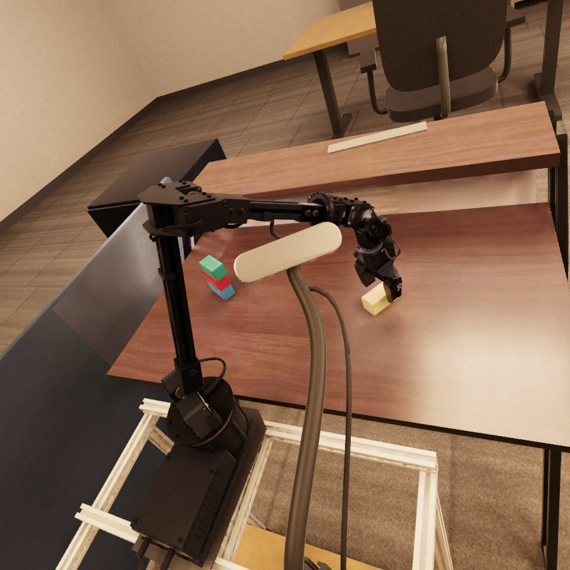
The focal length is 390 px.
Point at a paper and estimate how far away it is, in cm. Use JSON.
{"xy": [387, 133], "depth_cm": 86.0}
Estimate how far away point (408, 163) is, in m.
0.75
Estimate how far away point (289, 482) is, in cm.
121.9
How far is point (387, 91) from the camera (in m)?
2.02
